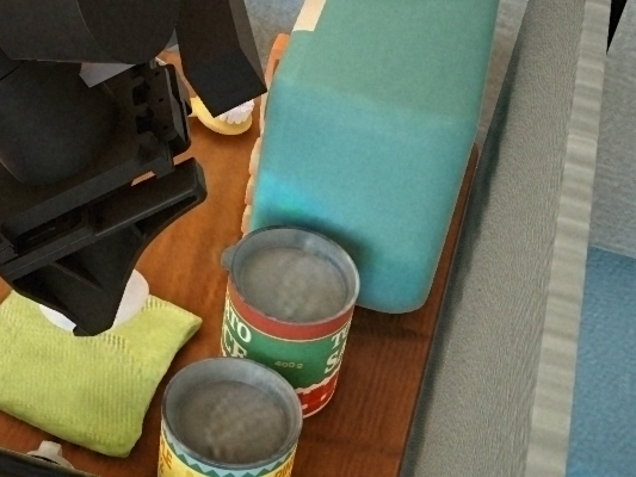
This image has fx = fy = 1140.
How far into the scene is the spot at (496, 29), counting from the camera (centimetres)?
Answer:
96.0 centimetres
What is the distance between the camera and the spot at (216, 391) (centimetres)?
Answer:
56.7 centimetres
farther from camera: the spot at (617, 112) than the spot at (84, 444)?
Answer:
yes
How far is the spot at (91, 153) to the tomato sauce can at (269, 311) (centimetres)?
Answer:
13.3 centimetres
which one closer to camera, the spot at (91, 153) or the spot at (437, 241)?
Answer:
the spot at (91, 153)
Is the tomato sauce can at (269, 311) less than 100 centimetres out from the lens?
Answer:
yes
